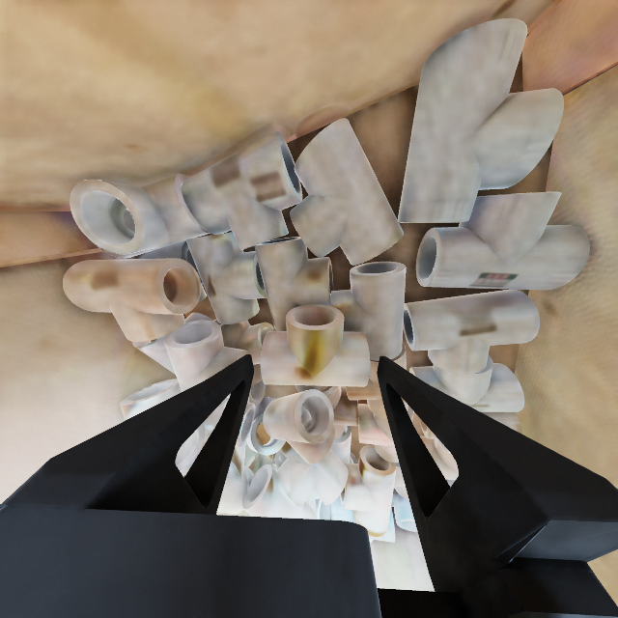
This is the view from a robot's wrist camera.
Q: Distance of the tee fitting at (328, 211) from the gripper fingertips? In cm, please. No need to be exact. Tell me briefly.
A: 8 cm away.
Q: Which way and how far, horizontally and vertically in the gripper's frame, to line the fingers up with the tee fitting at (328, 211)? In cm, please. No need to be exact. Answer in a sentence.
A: Go 1 cm to the right and 8 cm up.
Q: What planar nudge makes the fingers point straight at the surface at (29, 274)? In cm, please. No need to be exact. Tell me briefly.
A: 16 cm to the left and 5 cm up.
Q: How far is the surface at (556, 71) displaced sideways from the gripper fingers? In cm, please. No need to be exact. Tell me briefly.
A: Probably 9 cm to the right.
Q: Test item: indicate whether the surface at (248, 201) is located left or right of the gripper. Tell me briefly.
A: From what I can see, left.
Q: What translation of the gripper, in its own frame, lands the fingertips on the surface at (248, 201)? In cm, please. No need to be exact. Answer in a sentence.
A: The hand-frame displacement from the fingertips to the surface at (248, 201) is 4 cm to the left, 9 cm up and 3 cm forward.
